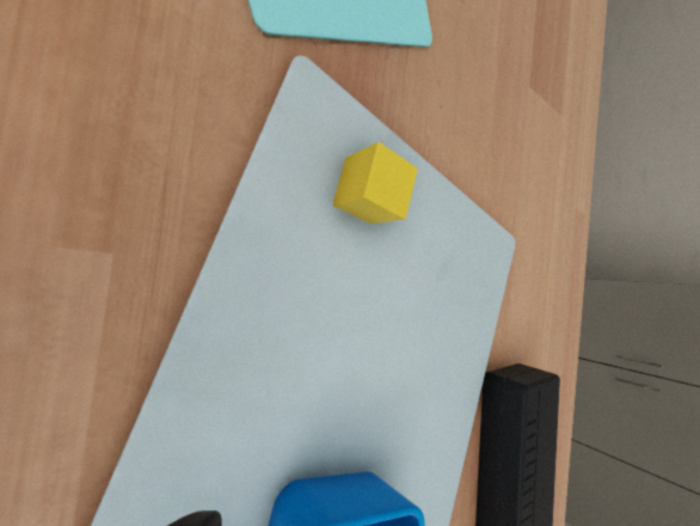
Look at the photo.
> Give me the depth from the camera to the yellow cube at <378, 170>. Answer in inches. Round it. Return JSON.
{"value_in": 5}
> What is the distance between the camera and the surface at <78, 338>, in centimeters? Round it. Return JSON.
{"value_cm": 9}
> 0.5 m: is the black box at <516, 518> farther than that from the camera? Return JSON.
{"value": false}
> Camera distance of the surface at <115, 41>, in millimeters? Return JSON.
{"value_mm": 96}
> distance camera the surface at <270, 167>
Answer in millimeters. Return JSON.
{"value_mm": 121}
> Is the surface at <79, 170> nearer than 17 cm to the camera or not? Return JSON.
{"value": true}
